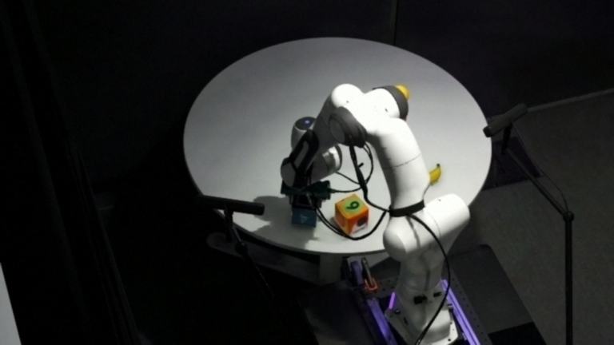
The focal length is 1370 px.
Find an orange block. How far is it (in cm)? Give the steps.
Location: (348, 213)
Opposite edges: (344, 198), (359, 229)
Apparent span = sqrt((359 - 344)**2 + (229 - 198)**2) = 34 px
Real span ~ 10.3 cm
Depth = focal length * real span / apparent span = 1370 * 10.3 / 34 = 415.0 cm
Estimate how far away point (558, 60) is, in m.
5.461
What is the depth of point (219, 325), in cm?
482.3
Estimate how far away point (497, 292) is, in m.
3.902
